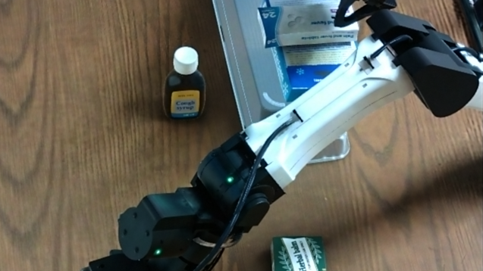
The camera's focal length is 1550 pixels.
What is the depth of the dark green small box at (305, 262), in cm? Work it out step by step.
True span ≈ 6.6 cm
Edges: (271, 262), (325, 262)
Span in the image = 325 - 271 = 54 px
Distance from the camera = focal length * true span / span in the image = 1550 * 6.6 / 54 = 189.4 cm
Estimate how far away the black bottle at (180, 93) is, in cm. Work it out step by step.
True span ≈ 5.5 cm
Edges: (163, 93), (205, 93)
Span in the image = 205 - 163 = 42 px
Distance from the camera = focal length * true span / span in the image = 1550 * 5.5 / 42 = 203.0 cm
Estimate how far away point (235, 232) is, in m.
1.659
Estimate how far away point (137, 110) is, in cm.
204.7
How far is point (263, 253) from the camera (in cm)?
191.7
